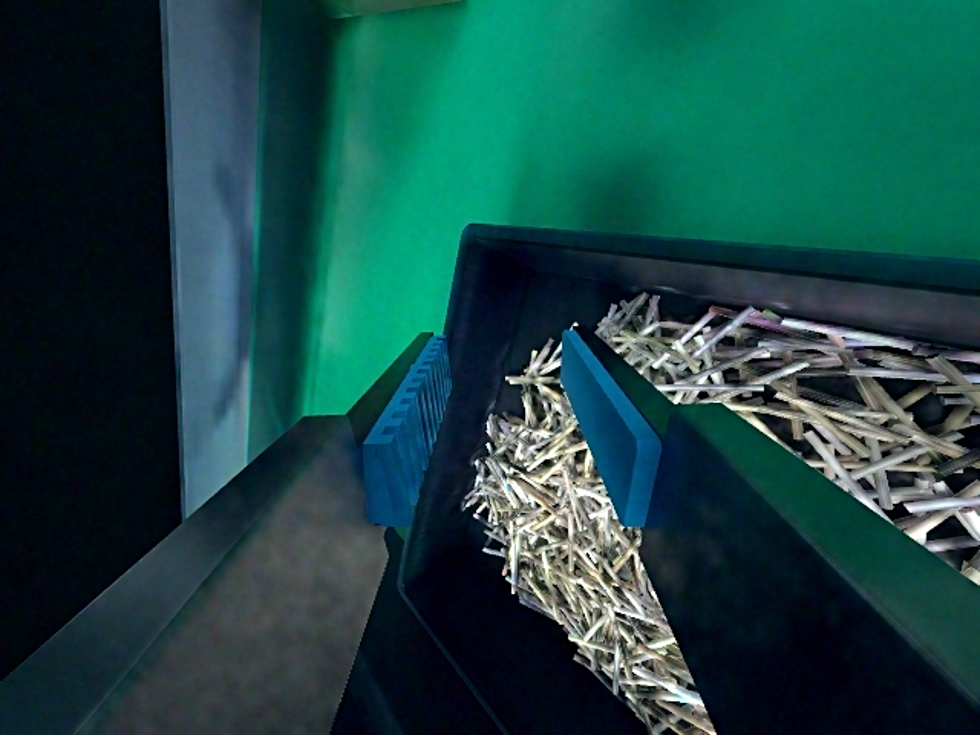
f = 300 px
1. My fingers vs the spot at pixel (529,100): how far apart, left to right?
11 mm to the right
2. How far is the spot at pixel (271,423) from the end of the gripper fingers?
Roughly 444 mm
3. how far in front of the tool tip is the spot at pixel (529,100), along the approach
Roughly 93 mm
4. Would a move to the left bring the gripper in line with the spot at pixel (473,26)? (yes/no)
Yes
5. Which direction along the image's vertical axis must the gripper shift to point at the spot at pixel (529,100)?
Up
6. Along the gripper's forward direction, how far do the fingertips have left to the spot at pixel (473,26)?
Roughly 129 mm
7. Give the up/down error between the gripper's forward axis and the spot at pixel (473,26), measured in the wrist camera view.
128 mm up
